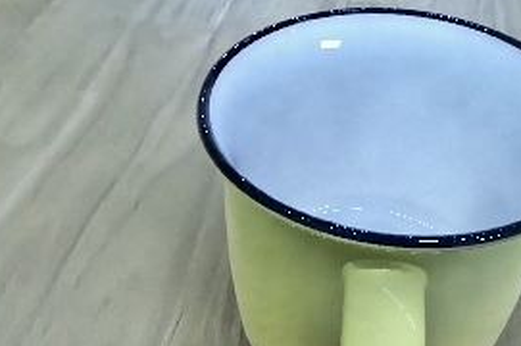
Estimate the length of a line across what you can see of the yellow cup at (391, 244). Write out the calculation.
Actual size ≈ 8.9 cm
Endpoints: (196, 127), (509, 316)
Apparent size = √((509 - 196)² + (316 - 127)²) = 366 px
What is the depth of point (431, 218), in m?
0.22
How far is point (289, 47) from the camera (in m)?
0.17
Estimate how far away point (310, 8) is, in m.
0.35
